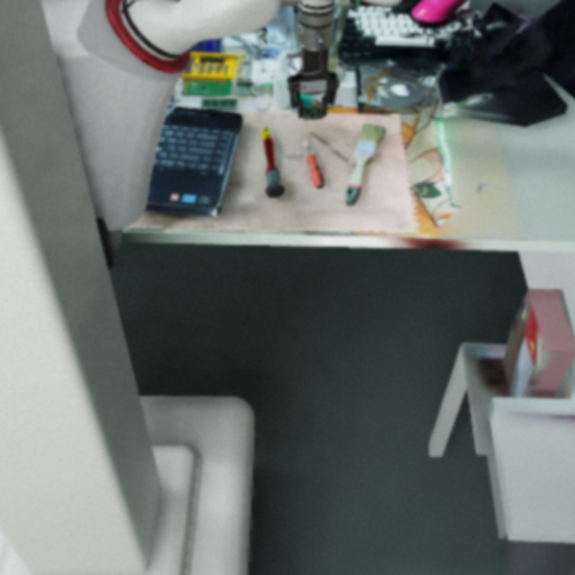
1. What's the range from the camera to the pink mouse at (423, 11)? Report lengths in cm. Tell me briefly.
About 135 cm from the camera.
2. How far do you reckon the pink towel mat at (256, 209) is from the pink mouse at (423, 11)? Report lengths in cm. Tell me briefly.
approx 57 cm
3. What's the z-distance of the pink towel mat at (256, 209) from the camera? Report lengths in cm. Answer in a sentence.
Its depth is about 115 cm.
